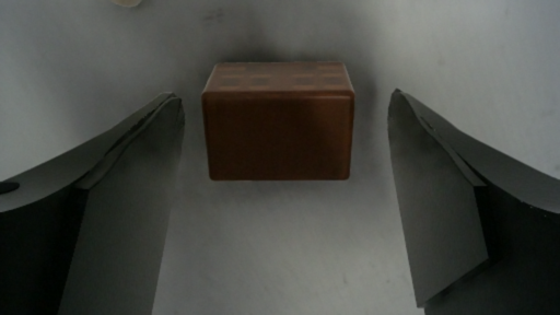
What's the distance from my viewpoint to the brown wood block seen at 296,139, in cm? roughly 14.3 cm
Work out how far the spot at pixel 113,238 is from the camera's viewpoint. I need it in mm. roughly 96 mm
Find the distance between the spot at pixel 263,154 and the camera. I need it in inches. roughly 5.7 in
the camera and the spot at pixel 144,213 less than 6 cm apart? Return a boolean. false
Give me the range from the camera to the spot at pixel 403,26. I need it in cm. roughly 15.8 cm
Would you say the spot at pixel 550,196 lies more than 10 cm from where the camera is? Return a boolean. false
